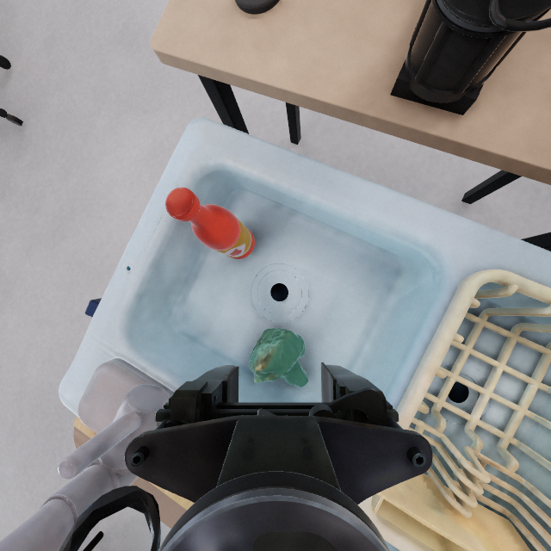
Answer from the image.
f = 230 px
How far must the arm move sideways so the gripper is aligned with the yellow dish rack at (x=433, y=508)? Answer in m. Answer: Right by 0.103 m.
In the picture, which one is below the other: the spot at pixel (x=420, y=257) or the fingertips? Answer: The fingertips.
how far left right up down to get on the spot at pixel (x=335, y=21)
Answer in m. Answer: Right by 0.077 m, up by 0.408 m.
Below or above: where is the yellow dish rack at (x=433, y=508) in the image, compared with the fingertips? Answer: Below.
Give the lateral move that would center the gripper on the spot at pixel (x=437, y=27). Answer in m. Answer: Right by 0.143 m.
